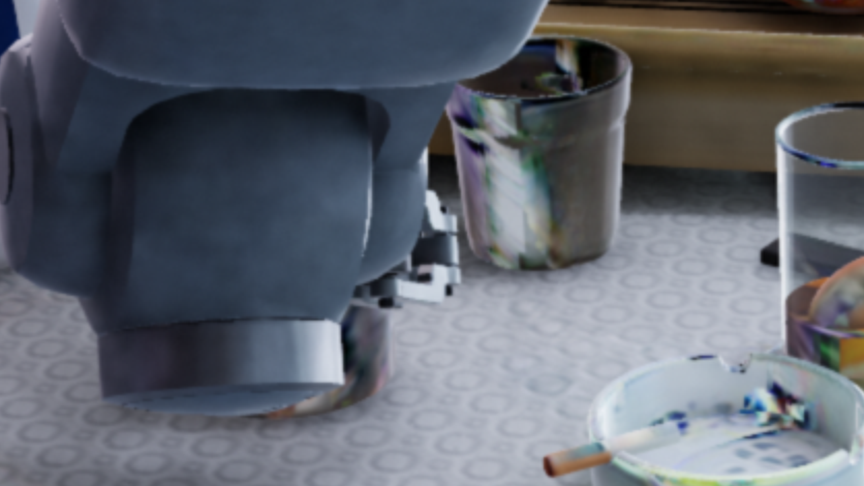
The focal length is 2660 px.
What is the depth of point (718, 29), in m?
1.061
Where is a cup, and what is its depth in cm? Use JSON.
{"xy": [538, 127], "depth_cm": 97.5}
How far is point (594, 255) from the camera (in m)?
1.015
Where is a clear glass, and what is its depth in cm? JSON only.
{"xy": [860, 158], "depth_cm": 92.2}
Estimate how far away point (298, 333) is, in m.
0.615
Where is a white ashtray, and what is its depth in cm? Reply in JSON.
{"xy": [790, 429], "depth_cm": 87.4}
